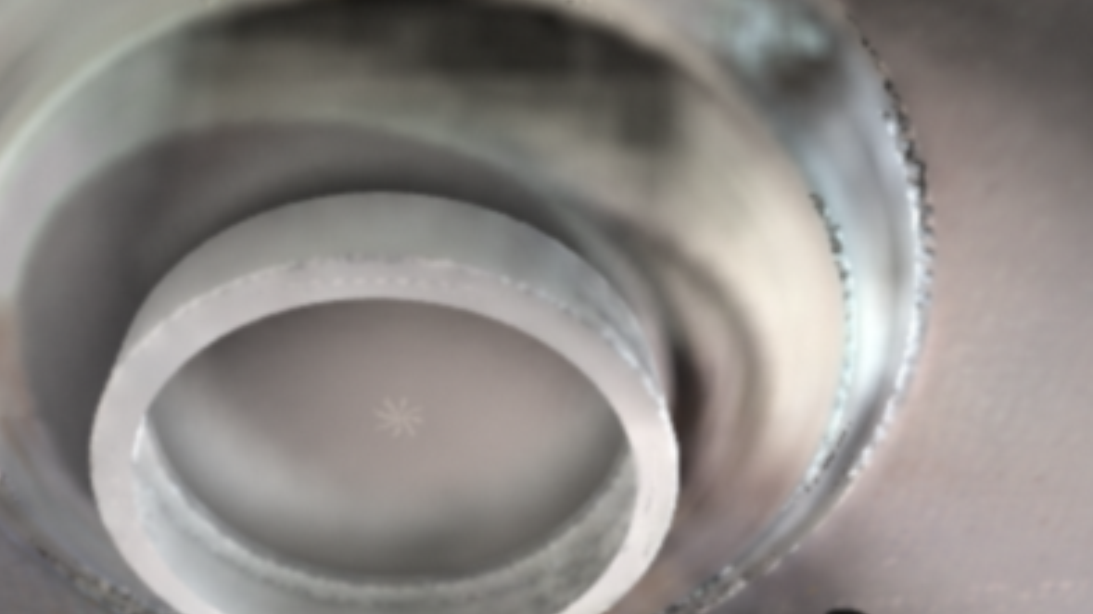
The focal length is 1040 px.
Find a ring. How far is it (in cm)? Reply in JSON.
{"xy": [240, 284], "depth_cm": 10.9}
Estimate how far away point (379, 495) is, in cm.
15.3
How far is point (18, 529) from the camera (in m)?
0.168
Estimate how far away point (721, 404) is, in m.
0.140
